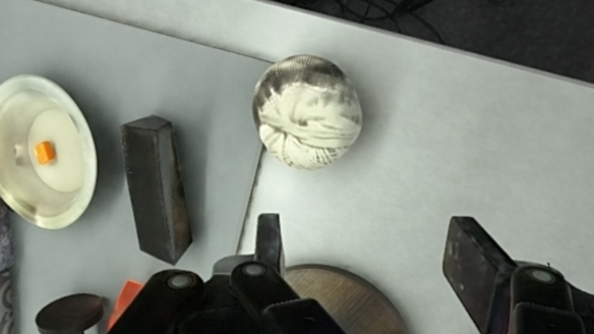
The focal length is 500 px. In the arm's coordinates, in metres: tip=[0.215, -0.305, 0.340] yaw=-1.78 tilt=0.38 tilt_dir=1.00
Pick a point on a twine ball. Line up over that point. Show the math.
Twine ball: at (293, 98)
Going straight down, the gripper lands at: (418, 144)
Offset right in the picture ≈ -0.084 m
Offset up in the picture ≈ 0.036 m
Picture right, in the arm's axes = (cos(yaw), sin(yaw)) = (cos(-1.78), sin(-1.78)) = (-0.208, -0.978)
Picture up, in the arm's axes = (-sin(yaw), cos(yaw)) = (0.978, -0.208)
Move = offset right * picture right + offset up * picture up = -0.084 * (-0.208, -0.978) + 0.036 * (0.978, -0.208) = (0.053, 0.075) m
Target = tip + move = (0.215, -0.305) + (0.053, 0.075) = (0.268, -0.230) m
Length of the move = sqrt(0.053^2 + 0.075^2) = 0.092 m
Lined up already (within 0.02 m)? 0.092 >= 0.02, so no
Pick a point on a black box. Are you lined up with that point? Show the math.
Black box: at (164, 212)
Going straight down, the gripper lands at: (418, 144)
Offset right in the picture ≈ -0.204 m
Offset up in the picture ≈ -0.068 m
Picture right, in the arm's axes = (cos(yaw), sin(yaw)) = (cos(-1.78), sin(-1.78)) = (-0.208, -0.978)
Picture up, in the arm's axes = (-sin(yaw), cos(yaw)) = (0.978, -0.208)
Move = offset right * picture right + offset up * picture up = -0.204 * (-0.208, -0.978) + (-0.068) * (0.978, -0.208) = (-0.024, 0.214) m
Target = tip + move = (0.215, -0.305) + (-0.024, 0.214) = (0.191, -0.091) m
Length of the move = sqrt((-0.024)^2 + 0.214^2) = 0.215 m
Lined up (within 0.02 m)? 0.215 >= 0.02, so no
